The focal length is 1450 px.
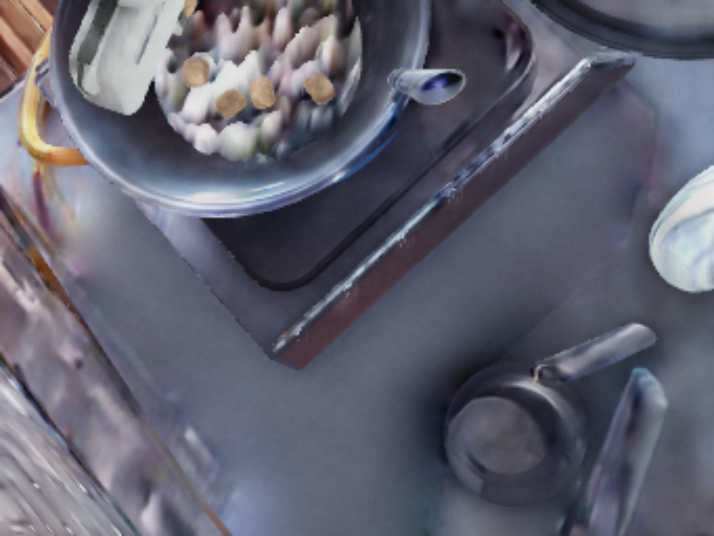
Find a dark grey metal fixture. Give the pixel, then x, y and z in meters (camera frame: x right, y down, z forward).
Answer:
(509,457), at (0.112, 0.138, 1.057)

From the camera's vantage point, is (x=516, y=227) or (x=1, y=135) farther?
(x=1, y=135)

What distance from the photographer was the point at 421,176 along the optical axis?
3.456ft

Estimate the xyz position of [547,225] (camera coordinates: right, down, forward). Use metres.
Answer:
(0.151, -0.034, 1.138)

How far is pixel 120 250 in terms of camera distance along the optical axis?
1.217 metres

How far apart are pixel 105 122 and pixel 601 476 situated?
0.449 m

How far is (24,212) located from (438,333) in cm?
37.4

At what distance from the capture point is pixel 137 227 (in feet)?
3.995

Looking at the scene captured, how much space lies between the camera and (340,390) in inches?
45.32

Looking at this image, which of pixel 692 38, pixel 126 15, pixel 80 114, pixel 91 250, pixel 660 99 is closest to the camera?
pixel 692 38

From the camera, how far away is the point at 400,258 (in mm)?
1089

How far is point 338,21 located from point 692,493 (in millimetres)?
435

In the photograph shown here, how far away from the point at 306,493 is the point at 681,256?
1.126 feet

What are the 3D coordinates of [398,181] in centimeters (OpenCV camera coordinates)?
(3.1, -6.3, 105.3)

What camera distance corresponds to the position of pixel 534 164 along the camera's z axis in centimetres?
115.0

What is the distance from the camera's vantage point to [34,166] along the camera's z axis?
1.251 metres

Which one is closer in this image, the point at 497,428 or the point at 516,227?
the point at 497,428

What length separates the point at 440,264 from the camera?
115.2cm
